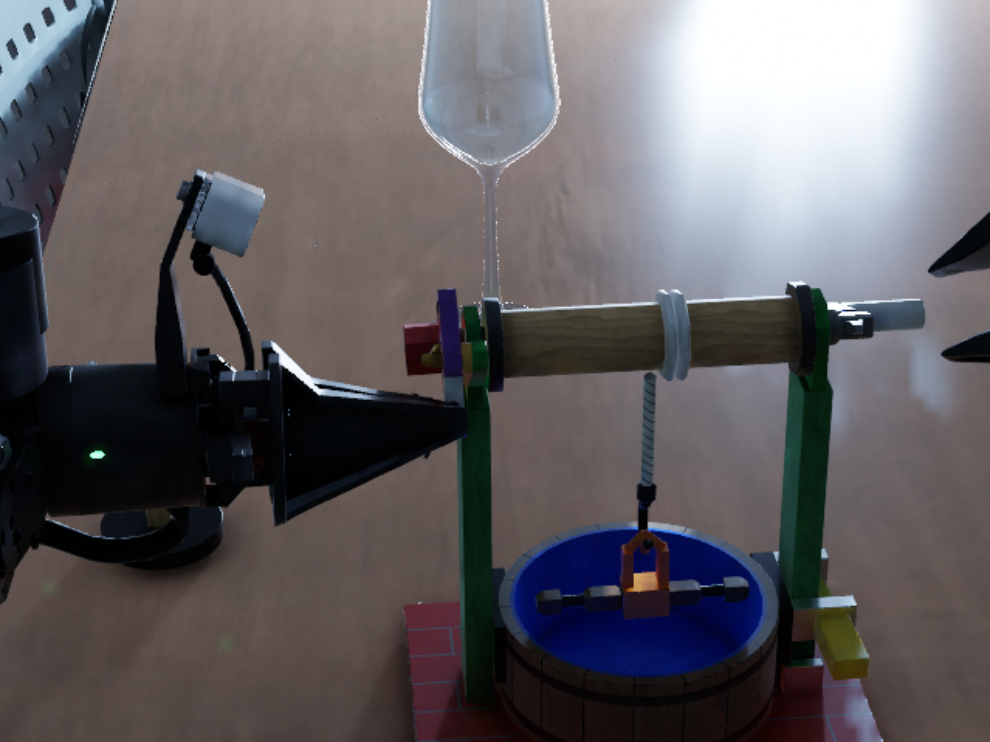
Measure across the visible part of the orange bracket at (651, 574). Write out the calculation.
True span ≈ 2.1 cm
Edge pixels: (620, 574), (669, 574)
Span in pixels = 669 − 620 = 49 px
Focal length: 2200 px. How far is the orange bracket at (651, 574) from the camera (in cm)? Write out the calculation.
Distance from the camera = focal length × true span / span in pixels = 2200 × 2.1 / 49 = 94.3 cm
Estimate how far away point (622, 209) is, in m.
1.41
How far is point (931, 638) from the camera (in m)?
1.01
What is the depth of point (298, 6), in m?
1.74
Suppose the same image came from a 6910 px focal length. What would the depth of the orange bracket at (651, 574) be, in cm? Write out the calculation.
Distance from the camera = focal length × true span / span in pixels = 6910 × 2.1 / 49 = 296.1 cm
